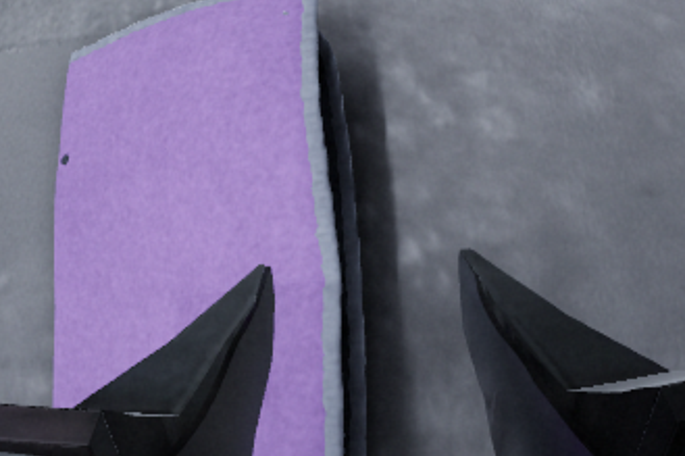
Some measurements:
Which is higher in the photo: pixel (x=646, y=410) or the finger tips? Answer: The finger tips
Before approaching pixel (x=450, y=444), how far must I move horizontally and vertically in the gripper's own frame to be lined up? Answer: Right 4 cm, down 9 cm
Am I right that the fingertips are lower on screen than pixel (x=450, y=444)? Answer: No
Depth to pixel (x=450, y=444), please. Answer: About 19 cm
